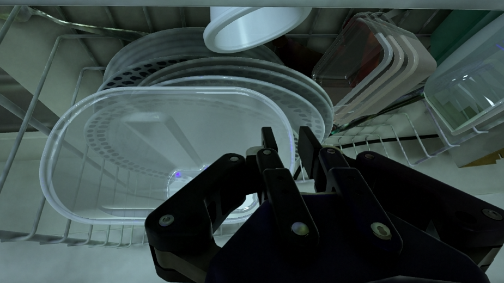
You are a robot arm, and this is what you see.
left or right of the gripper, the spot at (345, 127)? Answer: right
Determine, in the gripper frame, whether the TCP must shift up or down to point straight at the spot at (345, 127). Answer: down
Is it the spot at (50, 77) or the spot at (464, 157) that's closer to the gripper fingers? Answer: spot at (50, 77)
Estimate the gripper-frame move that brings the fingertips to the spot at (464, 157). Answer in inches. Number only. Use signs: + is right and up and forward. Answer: (13.8, -5.1, 7.3)
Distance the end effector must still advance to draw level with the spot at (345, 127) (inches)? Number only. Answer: 7.8
